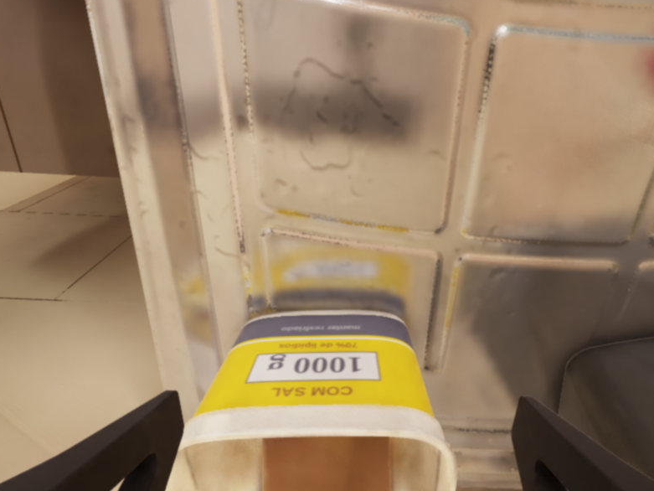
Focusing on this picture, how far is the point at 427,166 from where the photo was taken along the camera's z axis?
10.01 inches

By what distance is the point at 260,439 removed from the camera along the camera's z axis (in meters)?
0.314

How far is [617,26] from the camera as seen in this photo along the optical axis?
8.47 inches

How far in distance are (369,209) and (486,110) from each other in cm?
9.1

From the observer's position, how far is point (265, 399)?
226 millimetres

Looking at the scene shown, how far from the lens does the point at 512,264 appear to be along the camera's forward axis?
0.912ft

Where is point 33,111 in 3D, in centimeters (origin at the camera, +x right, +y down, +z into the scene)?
(-78.5, -35.8, 121.1)

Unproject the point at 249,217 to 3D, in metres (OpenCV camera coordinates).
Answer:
(-0.050, -0.018, 0.280)

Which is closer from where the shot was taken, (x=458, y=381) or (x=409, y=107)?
(x=409, y=107)

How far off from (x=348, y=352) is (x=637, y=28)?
244mm

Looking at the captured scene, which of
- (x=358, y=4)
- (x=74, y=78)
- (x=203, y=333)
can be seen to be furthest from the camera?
(x=74, y=78)

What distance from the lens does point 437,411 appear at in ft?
1.122

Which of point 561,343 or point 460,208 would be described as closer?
point 460,208

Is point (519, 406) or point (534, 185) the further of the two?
point (534, 185)

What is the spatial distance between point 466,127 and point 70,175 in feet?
4.332

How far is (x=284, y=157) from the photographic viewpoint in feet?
0.852

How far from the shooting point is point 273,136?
0.255m

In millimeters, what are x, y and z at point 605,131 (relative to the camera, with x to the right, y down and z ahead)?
(165, -68, 236)

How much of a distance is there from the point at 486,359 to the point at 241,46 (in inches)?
10.71

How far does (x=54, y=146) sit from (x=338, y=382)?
131.6 cm

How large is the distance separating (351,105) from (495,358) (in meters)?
0.215

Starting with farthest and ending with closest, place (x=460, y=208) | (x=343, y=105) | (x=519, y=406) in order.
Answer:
(x=460, y=208)
(x=343, y=105)
(x=519, y=406)

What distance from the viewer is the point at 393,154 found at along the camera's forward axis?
9.97 inches
